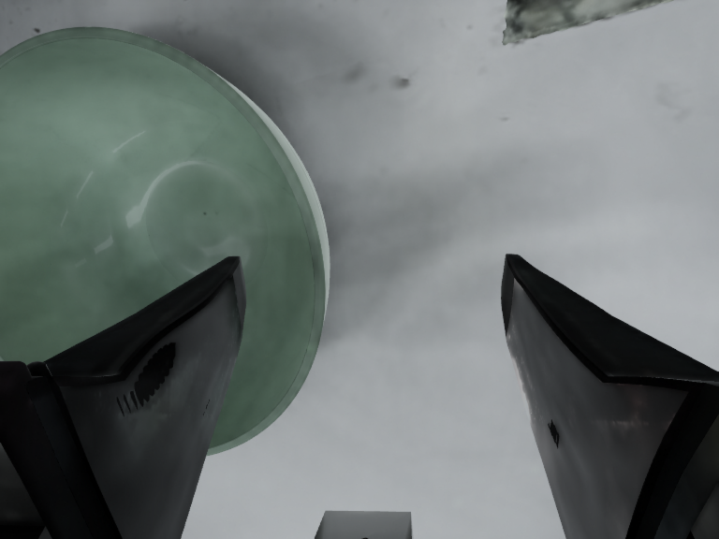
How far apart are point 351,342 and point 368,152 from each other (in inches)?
2.92

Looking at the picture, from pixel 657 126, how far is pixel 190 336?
0.488ft

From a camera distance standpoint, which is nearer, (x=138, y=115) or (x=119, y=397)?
(x=119, y=397)

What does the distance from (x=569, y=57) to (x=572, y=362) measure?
0.382 ft

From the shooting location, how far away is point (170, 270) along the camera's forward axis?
0.222 m

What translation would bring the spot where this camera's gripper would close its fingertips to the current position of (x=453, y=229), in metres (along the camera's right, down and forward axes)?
(0.030, -0.015, 0.057)

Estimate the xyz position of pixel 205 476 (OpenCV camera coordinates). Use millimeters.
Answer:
(-73, 98, 259)

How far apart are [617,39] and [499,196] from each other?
5.7 cm

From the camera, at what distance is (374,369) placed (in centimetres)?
21.7

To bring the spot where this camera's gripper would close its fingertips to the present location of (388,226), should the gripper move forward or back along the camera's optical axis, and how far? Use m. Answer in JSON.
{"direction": "forward", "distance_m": 0.064}

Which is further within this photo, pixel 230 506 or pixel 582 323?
pixel 230 506

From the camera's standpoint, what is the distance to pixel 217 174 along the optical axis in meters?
0.204

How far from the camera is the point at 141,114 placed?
0.643 feet

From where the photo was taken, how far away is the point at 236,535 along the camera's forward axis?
0.869 feet

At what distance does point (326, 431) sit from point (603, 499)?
0.161 meters

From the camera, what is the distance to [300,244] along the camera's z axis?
198 mm

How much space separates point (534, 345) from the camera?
105 millimetres

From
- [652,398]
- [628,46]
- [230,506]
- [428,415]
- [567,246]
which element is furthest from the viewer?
[230,506]

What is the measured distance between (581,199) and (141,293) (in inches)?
6.74

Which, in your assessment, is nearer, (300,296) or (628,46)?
(628,46)

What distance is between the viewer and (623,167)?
0.562ft

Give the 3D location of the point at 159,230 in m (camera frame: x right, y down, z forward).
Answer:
(-0.080, -0.016, 0.218)

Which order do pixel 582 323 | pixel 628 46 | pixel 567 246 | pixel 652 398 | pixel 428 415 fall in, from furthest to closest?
pixel 428 415, pixel 567 246, pixel 628 46, pixel 582 323, pixel 652 398

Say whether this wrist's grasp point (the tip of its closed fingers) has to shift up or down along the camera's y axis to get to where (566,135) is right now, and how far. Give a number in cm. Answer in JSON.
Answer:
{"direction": "up", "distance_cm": 4.4}

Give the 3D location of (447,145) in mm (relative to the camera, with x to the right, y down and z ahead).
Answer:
(30, -42, 184)

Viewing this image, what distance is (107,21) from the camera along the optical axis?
0.672 ft

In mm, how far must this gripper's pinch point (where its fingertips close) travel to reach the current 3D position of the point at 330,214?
73
